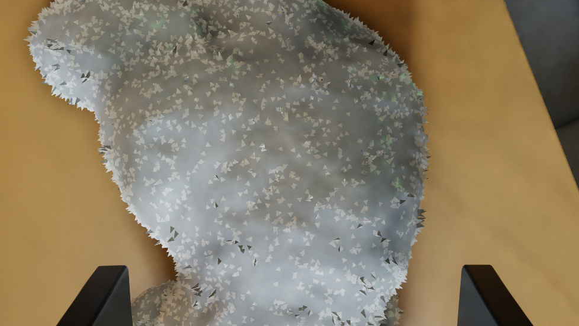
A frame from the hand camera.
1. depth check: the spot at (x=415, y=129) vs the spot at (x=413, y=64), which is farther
the spot at (x=413, y=64)
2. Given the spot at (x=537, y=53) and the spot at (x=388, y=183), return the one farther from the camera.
the spot at (x=537, y=53)
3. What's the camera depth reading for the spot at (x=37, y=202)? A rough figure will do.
23 centimetres
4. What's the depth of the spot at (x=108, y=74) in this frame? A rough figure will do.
17 centimetres
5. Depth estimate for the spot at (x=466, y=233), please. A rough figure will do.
23 centimetres
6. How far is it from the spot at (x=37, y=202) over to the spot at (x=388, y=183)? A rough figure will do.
13 centimetres
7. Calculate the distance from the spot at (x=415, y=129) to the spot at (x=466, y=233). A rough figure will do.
7 centimetres
